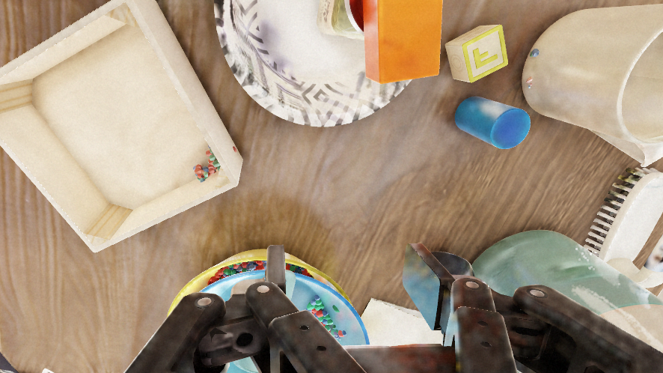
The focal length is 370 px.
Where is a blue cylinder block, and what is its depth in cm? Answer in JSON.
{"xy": [486, 114], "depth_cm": 28.0}
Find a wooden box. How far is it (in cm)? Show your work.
Pixel: (82, 87)
Edge pixels: (30, 180), (198, 78)
Size in the image = √((198 - 30)² + (180 - 78)²) = 197 px
True size ≈ 14.0 cm
Depth = focal length × true size / size in the image = 370 × 14.0 / 197 = 26.3 cm
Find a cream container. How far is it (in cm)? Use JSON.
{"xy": [624, 57], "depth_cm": 21.8}
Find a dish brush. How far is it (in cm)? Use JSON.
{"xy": [634, 209], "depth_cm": 35.1}
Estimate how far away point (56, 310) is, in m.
0.398
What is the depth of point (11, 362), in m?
0.429
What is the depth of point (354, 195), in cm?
35.4
